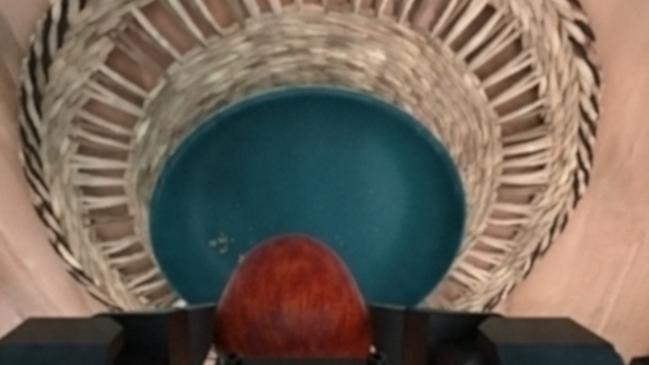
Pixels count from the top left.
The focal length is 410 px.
vertical gripper-frame offset to the round woven placemat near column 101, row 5 (meters)? Just the number. Count up as positive. -> 0.153
How should I move, left or right, to get my gripper in line with the round woven placemat? -> left
